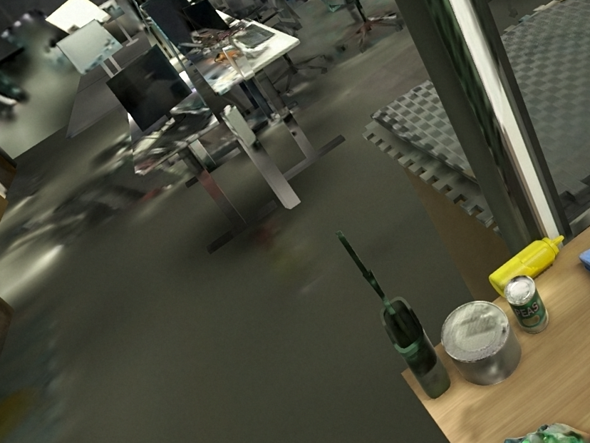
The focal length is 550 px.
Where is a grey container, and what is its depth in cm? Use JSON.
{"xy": [484, 327], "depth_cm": 72.4}
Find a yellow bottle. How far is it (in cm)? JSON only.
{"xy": [526, 262], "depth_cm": 80.5}
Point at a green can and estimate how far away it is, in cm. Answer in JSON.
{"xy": [530, 311], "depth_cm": 72.0}
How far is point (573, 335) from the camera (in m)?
0.715
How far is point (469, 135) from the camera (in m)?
0.778
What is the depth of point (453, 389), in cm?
73.6
